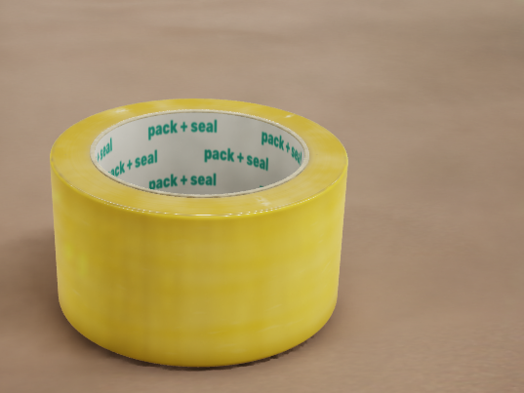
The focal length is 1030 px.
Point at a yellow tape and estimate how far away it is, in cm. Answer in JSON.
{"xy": [208, 243], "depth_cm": 33.2}
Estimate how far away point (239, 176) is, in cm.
41.9
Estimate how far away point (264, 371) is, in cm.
35.6
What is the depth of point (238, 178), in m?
0.420
